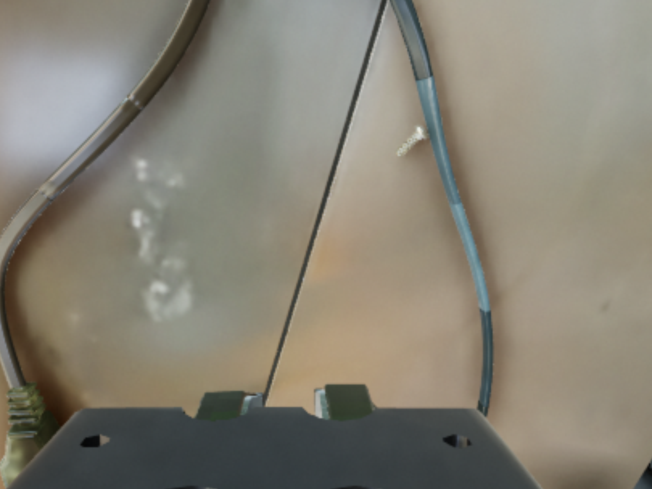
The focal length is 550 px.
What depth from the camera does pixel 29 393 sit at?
16.4 centimetres

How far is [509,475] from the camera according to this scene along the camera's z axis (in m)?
0.035

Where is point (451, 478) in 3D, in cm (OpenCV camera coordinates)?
(0.8, 1.5, 3.4)

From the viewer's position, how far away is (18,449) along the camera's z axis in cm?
16.5

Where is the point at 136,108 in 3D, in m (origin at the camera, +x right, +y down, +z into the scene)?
(-0.050, -0.035, 0.142)

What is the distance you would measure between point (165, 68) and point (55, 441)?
0.396ft

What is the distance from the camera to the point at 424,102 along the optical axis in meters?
0.153

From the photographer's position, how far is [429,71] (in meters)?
0.148

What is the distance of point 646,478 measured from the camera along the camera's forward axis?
0.374 m

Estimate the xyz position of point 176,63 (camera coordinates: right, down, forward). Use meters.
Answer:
(-0.039, -0.047, 0.141)

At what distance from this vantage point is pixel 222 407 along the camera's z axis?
0.288 ft

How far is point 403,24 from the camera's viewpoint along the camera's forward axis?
0.146 m

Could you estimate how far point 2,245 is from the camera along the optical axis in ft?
0.499

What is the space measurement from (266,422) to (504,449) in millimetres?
17

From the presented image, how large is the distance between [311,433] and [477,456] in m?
0.012
